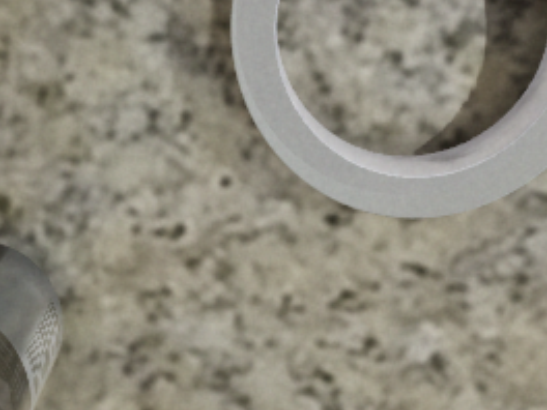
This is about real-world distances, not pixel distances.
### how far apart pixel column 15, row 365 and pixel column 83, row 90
I'd say 9.1 cm.

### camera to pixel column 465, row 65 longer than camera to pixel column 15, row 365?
Yes.

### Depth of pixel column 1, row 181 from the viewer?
Roughly 37.4 cm from the viewpoint.

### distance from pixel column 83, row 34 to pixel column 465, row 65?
The distance is about 10.7 cm.

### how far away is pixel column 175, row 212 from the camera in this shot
That's 37.7 cm.

